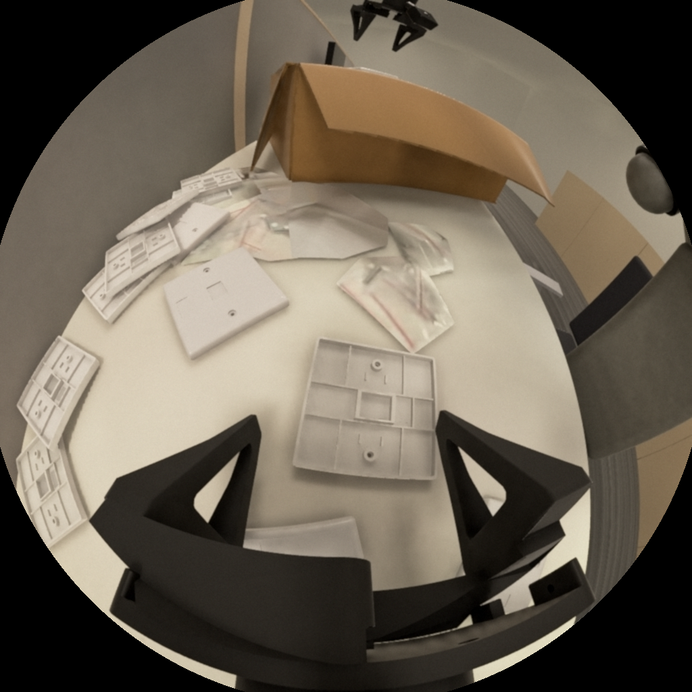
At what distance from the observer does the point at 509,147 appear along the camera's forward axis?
9.87 inches

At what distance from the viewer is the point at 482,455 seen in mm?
71

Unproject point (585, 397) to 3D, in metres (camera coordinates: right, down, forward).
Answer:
(0.329, 0.070, 0.223)

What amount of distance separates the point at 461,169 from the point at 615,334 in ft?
1.270

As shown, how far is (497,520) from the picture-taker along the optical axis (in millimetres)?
56

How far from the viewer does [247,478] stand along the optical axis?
9.4cm

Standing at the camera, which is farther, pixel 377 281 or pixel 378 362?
pixel 377 281

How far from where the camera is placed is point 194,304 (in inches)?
6.73

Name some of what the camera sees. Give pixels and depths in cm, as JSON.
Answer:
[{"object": "white faceplate", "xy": [384, 415], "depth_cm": 15.5}, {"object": "large brown cardboard box", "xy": [428, 132], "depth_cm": 19.6}]

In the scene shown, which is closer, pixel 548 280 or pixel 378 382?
pixel 378 382

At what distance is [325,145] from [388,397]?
35.1 centimetres

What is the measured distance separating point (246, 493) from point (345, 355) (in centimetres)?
11.1

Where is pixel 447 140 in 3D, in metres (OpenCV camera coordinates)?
(0.120, -0.243, 0.205)

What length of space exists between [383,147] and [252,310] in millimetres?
336

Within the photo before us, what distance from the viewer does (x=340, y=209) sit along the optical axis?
0.886 feet

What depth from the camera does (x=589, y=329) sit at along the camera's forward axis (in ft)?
2.361

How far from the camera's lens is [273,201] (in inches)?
10.70

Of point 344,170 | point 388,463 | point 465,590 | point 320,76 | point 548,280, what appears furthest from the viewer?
point 548,280
